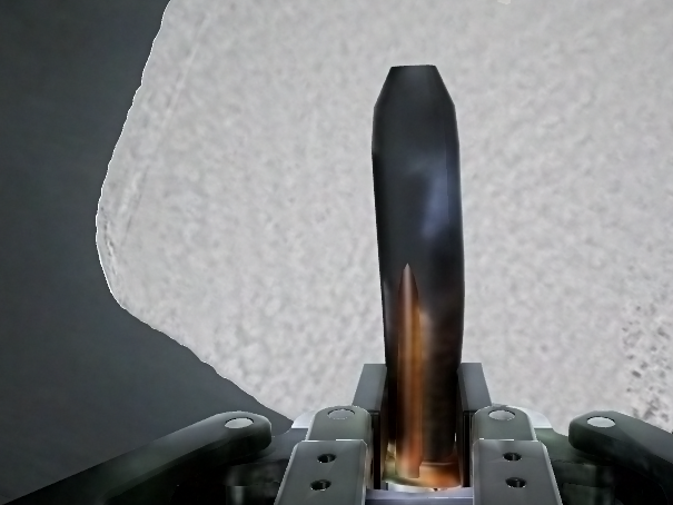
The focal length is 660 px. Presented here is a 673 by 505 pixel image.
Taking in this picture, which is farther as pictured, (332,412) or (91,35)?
(91,35)

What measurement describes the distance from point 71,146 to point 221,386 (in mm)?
123

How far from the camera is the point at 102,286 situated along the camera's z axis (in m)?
0.31

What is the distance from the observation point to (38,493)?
106 mm

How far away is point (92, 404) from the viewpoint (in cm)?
33.0

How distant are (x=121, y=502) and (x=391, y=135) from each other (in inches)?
3.71

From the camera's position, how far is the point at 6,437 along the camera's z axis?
1.156ft

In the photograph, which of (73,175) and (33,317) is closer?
(73,175)

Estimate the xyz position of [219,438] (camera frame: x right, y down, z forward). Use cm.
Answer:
(-2.0, 3.3, 12.2)

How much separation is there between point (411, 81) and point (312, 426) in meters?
0.08

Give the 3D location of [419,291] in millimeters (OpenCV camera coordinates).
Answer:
(21, 10, 160)

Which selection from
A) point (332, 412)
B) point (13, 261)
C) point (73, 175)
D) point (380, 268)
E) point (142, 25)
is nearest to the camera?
point (332, 412)

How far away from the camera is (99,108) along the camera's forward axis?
295 millimetres

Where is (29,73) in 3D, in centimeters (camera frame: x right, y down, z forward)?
(-13.0, -7.7, 30.4)

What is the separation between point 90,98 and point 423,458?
8.42 inches

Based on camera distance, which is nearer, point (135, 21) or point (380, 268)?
point (380, 268)

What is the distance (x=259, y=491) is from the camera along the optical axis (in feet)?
0.42

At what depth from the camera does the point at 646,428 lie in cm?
11.5

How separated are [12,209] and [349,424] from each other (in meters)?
0.25

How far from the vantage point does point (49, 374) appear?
33.5 centimetres

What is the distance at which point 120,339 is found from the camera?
0.32m

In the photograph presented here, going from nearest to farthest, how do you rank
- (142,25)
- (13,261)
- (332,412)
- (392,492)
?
(392,492) < (332,412) < (142,25) < (13,261)

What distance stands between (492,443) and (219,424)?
53mm
